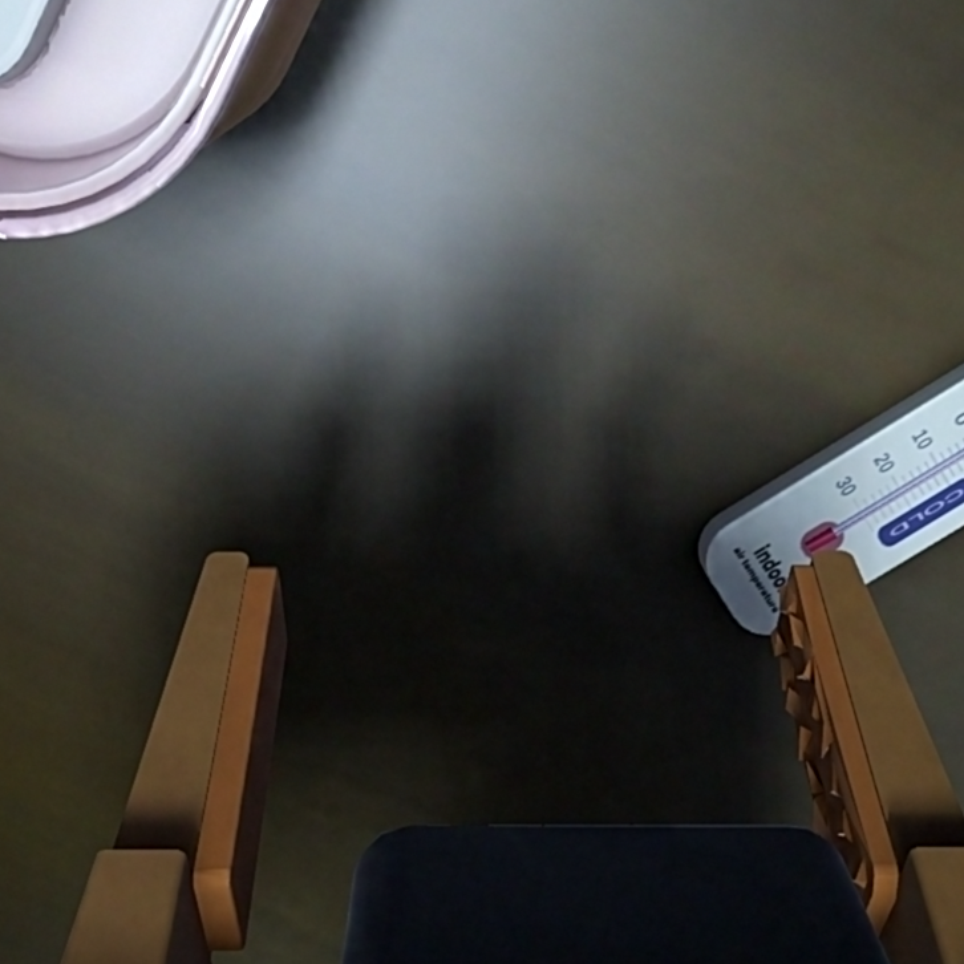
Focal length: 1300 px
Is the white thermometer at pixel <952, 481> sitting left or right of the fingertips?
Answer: Right
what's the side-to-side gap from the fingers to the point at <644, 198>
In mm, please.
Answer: Right 33mm
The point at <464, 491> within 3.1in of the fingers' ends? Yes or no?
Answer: No
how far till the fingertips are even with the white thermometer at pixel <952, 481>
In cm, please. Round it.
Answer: 12cm
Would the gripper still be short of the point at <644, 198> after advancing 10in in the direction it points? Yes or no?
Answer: No
